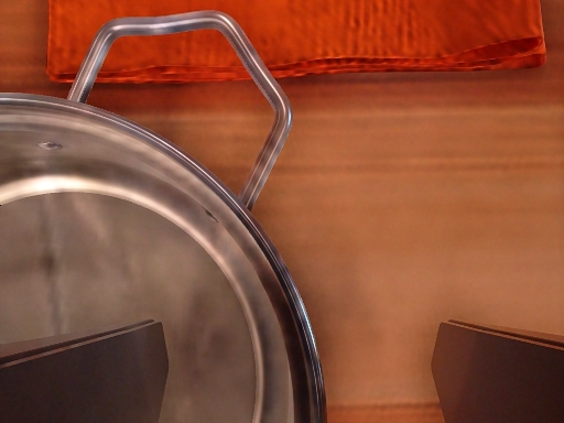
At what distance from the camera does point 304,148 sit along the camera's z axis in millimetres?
119

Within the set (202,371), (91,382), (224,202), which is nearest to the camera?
(91,382)

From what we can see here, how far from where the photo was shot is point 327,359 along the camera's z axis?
0.113m

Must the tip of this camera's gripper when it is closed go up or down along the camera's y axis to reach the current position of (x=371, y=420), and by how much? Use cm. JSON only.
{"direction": "down", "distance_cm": 1.8}

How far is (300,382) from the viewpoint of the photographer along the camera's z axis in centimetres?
8.7

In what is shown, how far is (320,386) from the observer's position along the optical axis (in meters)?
0.083

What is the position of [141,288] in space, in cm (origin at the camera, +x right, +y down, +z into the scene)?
(-2.8, 1.5, 11.4)

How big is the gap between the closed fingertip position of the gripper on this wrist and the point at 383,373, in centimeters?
2.4

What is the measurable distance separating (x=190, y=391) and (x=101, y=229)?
0.119 feet

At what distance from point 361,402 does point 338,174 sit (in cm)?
4.5

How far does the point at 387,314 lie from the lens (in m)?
0.115

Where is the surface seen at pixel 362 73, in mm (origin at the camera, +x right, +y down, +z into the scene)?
(17, -29, 120)

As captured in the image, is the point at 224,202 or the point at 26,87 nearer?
the point at 224,202

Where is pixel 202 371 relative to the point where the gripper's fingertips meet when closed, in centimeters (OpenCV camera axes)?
(-1.9, 0.9, 1.2)

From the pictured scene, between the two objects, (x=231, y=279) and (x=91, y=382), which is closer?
(x=91, y=382)

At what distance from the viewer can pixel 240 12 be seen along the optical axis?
11.2cm

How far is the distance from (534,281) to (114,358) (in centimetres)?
8.4

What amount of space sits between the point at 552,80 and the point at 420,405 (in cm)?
7.2

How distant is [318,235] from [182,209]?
0.028 metres

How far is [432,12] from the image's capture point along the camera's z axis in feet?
0.372

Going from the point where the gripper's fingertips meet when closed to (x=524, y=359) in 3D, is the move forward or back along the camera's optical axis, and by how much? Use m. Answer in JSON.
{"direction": "back", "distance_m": 0.035}

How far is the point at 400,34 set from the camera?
4.41 inches

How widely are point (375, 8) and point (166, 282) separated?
0.220 ft

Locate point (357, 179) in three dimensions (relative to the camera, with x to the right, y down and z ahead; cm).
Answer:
(1.5, -0.7, 11.8)

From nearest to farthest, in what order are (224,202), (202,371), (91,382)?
1. (91,382)
2. (224,202)
3. (202,371)

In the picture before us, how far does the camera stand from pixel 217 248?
0.375 ft

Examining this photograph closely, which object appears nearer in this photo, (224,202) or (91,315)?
(224,202)
